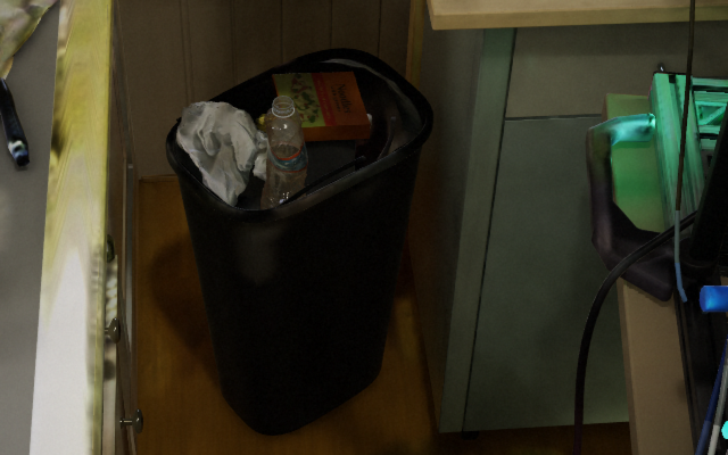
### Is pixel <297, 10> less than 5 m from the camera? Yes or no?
Yes.

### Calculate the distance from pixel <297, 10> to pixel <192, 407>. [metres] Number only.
0.68

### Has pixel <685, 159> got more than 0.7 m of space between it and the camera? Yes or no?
Yes.

